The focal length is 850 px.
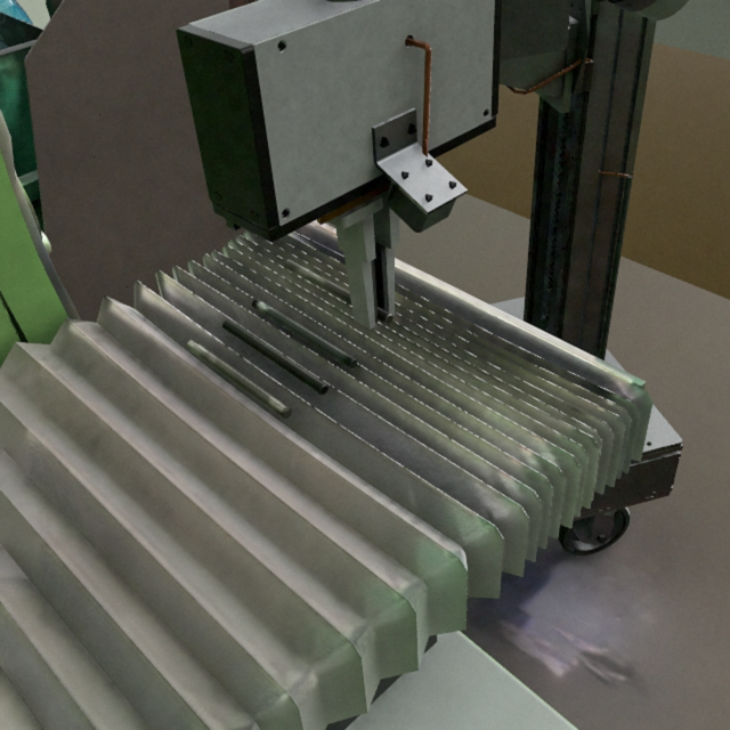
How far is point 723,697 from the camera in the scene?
58.89 inches

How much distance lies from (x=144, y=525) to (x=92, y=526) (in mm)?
25

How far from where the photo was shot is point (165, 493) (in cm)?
40.7

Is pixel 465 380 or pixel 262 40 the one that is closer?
pixel 262 40

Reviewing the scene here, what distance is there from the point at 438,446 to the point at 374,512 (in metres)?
0.056

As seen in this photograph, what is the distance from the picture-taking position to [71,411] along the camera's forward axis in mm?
459

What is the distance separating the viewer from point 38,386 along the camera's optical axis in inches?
18.86

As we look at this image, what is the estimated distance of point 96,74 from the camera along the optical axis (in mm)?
642

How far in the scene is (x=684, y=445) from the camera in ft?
6.477

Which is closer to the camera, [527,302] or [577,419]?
[577,419]

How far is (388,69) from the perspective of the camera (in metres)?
0.368

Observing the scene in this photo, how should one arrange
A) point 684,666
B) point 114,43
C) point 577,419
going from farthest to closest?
point 684,666 > point 114,43 > point 577,419

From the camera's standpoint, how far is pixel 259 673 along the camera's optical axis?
33.0 centimetres

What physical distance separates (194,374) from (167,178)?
313 millimetres

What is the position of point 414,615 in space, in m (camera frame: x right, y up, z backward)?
(0.021, -0.104, -0.350)

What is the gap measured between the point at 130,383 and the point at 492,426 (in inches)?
7.90

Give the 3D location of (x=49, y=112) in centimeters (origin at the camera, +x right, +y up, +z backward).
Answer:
(-23.5, 18.8, -63.0)

